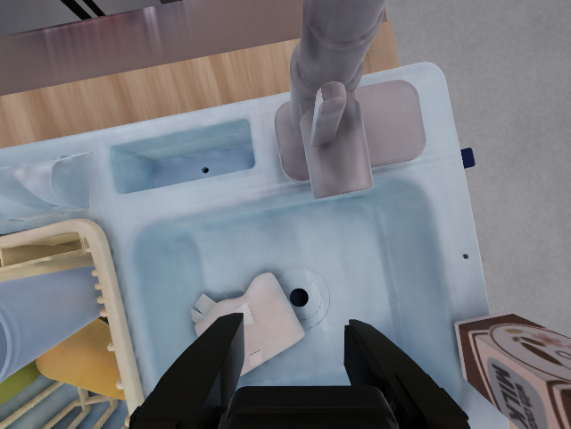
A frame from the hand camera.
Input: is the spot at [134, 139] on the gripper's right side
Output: no
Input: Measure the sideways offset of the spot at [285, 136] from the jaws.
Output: left 0.4 centimetres
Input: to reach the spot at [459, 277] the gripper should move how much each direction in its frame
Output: right 11.0 centimetres; up 2.1 centimetres; forward 2.7 centimetres
